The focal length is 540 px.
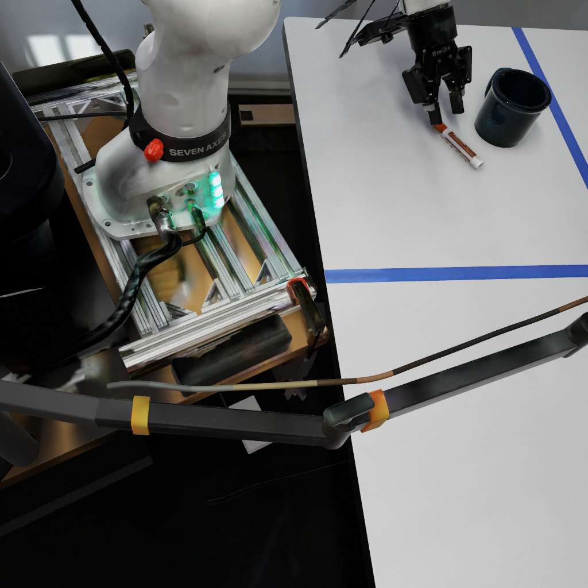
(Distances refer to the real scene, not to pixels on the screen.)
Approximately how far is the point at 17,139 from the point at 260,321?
35.1 centimetres

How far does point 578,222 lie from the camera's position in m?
0.915

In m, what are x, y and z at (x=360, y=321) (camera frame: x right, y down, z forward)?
(0.095, 0.039, 0.769)

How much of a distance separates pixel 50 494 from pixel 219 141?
2.660ft

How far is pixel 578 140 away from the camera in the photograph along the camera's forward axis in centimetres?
101.8

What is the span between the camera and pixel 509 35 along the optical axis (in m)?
1.158

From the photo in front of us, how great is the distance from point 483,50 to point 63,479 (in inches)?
48.49

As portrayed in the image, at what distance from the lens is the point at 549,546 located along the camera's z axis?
0.649m

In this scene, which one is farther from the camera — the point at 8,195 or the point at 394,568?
the point at 394,568

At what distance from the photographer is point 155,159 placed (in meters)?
0.679

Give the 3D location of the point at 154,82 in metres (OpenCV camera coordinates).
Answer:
(-0.158, -0.240, 0.616)

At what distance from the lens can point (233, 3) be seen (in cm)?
47.8

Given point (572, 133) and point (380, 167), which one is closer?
point (380, 167)

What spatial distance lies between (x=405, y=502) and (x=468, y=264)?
1.238 ft

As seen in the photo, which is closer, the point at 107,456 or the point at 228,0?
the point at 228,0

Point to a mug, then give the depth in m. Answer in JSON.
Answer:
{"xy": [506, 95], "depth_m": 0.987}

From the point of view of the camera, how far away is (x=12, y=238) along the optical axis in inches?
21.77

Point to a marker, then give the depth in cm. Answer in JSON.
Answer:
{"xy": [448, 136], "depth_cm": 95.9}

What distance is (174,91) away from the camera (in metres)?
0.617
